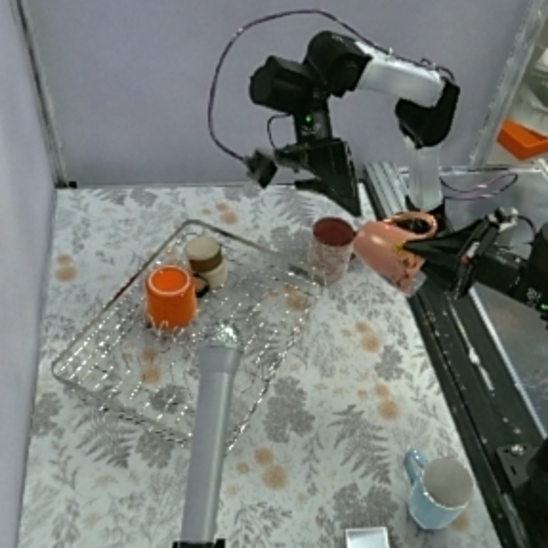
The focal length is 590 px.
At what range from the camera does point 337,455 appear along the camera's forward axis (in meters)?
1.006

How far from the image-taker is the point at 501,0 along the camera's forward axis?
4.138 feet

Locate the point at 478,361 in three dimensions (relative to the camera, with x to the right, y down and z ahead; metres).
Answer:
(0.410, 0.176, 1.147)

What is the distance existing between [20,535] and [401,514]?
560mm

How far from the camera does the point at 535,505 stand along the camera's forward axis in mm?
911

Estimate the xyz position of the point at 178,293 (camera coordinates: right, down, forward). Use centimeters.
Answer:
(-15.9, 3.2, 106.7)

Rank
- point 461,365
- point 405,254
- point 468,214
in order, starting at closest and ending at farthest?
point 405,254
point 461,365
point 468,214

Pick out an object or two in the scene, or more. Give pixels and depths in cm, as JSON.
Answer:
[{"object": "light blue cup", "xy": [455, 482], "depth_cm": 91.4}, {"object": "orange cup", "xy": [176, 304], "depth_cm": 107.6}, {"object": "salmon pink cup", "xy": [377, 247], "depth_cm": 80.4}, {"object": "grey microphone", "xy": [218, 335], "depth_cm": 62.5}]

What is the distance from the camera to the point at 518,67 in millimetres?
1378

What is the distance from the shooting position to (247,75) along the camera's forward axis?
1319 mm

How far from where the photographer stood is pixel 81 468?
973mm

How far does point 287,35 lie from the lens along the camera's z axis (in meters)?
1.260

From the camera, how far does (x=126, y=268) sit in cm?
125.2

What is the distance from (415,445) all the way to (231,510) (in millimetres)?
327

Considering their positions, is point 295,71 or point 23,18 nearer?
point 295,71

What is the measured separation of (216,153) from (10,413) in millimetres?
769

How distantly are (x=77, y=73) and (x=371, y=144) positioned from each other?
0.693 m

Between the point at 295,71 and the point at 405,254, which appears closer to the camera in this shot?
the point at 405,254
